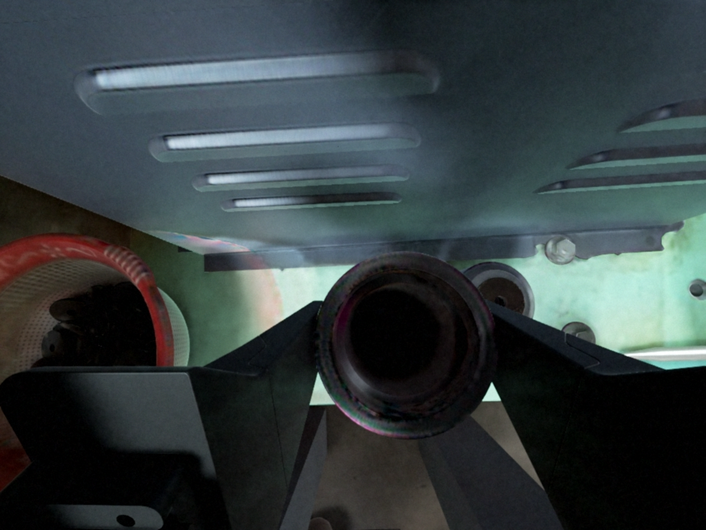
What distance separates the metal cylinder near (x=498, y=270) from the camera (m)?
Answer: 0.191 m.
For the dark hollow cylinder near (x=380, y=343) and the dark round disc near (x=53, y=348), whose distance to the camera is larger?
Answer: The dark round disc, it's more distant.
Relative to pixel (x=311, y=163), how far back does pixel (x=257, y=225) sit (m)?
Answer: 0.082 m behind.
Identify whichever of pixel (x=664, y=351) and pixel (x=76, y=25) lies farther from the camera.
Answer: Pixel (x=664, y=351) is further away.
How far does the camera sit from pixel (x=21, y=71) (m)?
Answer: Depth: 0.081 m.
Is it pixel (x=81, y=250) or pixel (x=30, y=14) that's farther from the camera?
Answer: Pixel (x=81, y=250), by depth.
